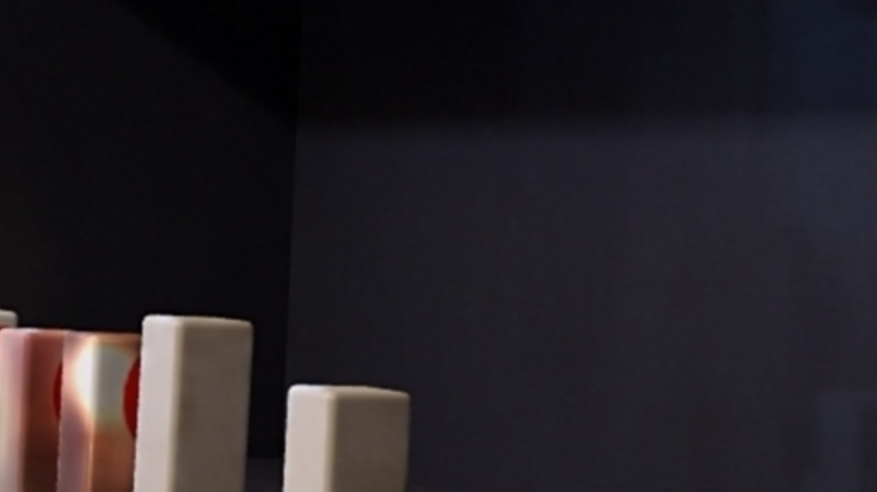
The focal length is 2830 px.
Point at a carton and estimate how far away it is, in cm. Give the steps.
Pixel: (191, 406)
Edges: (138, 438), (246, 444)
Apparent size = √((246 - 138)² + (444 - 438)²) = 108 px
Actual size ≈ 4.6 cm
Distance = focal length × actual size / apparent size = 2830 × 4.6 / 108 = 120.5 cm
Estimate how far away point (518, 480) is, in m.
1.46
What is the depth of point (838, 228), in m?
1.24
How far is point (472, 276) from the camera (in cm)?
150.5
